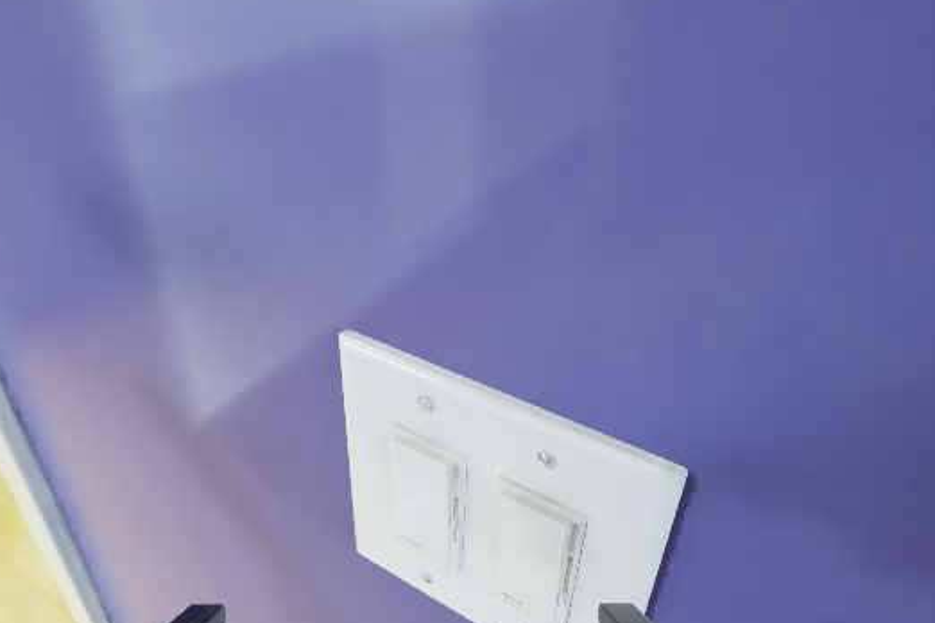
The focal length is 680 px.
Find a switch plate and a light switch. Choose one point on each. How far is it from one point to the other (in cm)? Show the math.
Switch plate: pixel (574, 464), depth ~ 21.1 cm
Light switch: pixel (520, 575), depth ~ 24.9 cm
Offset across the image ~ 5.0 cm
Depth offset = 24.9 - 21.1 = 3.8 cm
Total distance = sqrt(offset across the image**2 + depth offset**2) = sqrt(5.0**2 + 3.8**2) = 6.3 cm
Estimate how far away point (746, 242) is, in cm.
15.6
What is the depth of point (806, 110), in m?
0.137
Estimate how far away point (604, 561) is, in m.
0.224
